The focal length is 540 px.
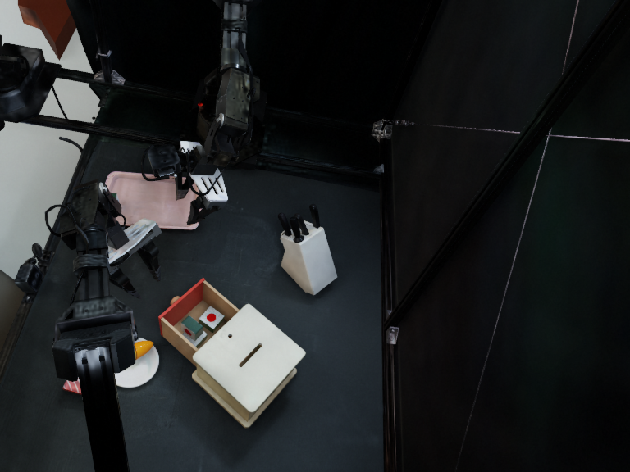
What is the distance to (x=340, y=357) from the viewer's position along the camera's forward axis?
3.734 ft

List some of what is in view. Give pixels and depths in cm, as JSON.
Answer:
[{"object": "white box", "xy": [257, 364], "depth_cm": 98.5}, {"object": "knife block", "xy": [306, 256], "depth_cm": 113.0}, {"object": "green-white block", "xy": [190, 324], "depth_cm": 103.6}]

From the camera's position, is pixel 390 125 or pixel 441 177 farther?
pixel 390 125

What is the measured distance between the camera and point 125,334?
700 millimetres

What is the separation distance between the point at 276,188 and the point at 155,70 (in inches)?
17.58

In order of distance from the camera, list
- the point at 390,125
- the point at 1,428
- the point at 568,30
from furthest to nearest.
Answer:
1. the point at 390,125
2. the point at 1,428
3. the point at 568,30

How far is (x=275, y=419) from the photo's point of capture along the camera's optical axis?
104.6 cm

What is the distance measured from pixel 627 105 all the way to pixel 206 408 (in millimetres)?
851

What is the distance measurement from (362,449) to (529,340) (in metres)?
0.52

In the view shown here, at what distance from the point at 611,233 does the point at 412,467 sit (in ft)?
1.99

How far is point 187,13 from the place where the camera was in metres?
1.27

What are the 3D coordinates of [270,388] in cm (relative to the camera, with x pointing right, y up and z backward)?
(-8.0, -27.3, -96.5)

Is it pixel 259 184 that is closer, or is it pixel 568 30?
pixel 568 30

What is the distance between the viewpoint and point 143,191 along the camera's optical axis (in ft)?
4.16

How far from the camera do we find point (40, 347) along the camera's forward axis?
1.04m

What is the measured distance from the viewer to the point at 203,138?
1323 millimetres

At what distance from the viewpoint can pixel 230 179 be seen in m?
1.34

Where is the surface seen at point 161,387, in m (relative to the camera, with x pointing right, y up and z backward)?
(-0.295, -0.290, -1.038)
